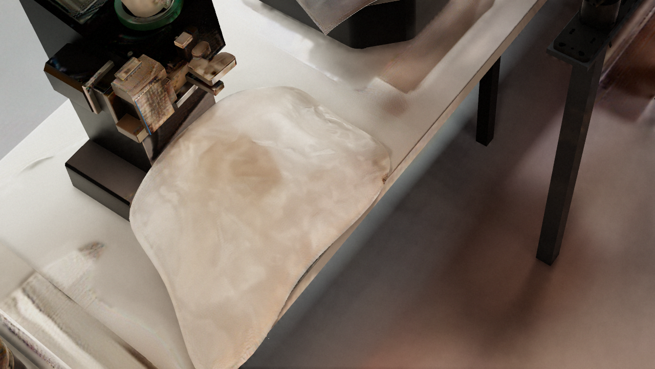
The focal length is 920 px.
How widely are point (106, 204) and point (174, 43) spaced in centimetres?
41.0

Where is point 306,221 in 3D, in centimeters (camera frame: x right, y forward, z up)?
(-3.4, 146.6, -5.8)

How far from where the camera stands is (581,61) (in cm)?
158.2

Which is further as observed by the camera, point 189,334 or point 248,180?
point 248,180

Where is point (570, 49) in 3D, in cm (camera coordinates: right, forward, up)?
(41.8, 158.7, 23.2)

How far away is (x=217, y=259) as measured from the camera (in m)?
1.407

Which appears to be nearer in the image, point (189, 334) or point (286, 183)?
point (189, 334)

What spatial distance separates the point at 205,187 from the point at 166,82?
263 mm

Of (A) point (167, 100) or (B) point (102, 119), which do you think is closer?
(A) point (167, 100)

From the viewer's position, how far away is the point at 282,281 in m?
1.421

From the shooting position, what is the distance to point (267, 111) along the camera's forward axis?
61.05 inches

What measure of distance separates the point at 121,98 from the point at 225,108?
33.1 centimetres

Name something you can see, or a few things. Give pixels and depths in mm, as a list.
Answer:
- green tape roll (161, 19): 1245 mm

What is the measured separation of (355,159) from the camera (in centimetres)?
152.4

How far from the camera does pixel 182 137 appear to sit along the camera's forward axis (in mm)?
1501

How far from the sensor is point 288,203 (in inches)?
57.94

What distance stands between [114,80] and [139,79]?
0.033 metres

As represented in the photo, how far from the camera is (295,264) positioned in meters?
1.439
